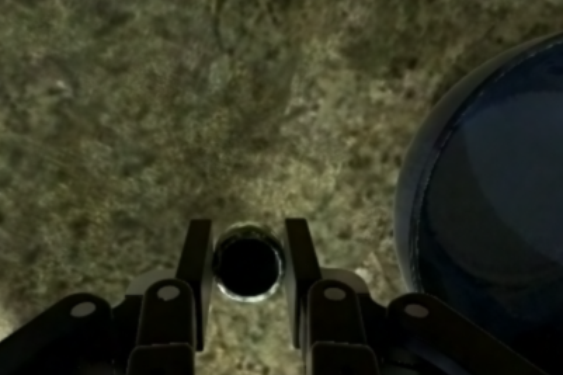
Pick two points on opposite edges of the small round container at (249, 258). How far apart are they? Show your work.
Actual size ~ 2.6 cm
Opposite edges: (249, 220), (249, 301)
Size in pixels = 301 - 220 = 81 px
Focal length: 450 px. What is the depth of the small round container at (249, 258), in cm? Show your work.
Depth = focal length * actual size / size in pixels = 450 * 2.6 / 81 = 14.4 cm
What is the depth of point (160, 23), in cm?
24.3
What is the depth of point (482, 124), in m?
0.247
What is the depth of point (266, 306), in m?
0.262
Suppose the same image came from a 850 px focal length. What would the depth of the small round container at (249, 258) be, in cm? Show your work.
Depth = focal length * actual size / size in pixels = 850 * 2.6 / 81 = 27.3 cm
